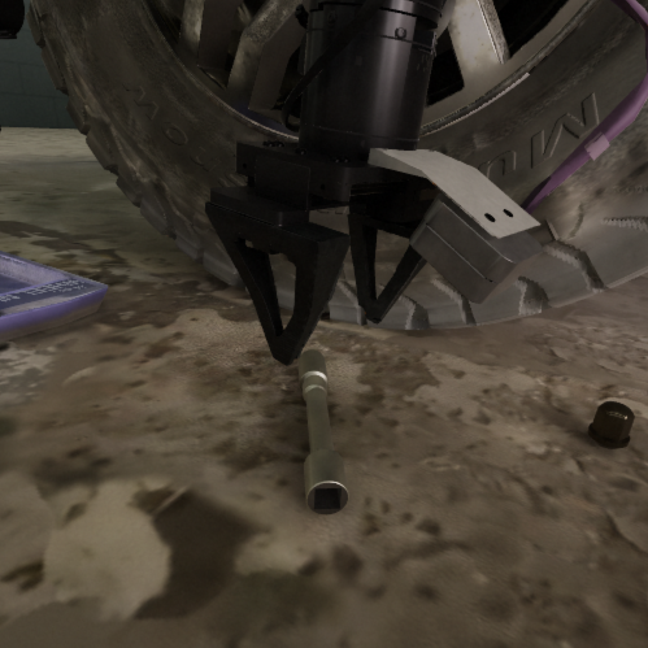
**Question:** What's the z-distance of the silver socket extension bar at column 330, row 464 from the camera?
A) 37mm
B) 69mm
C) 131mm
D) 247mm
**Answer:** D)

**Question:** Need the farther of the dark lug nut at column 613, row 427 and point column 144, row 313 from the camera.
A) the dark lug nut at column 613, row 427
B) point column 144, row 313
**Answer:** B)

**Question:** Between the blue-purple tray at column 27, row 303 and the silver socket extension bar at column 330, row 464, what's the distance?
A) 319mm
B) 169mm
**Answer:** A)

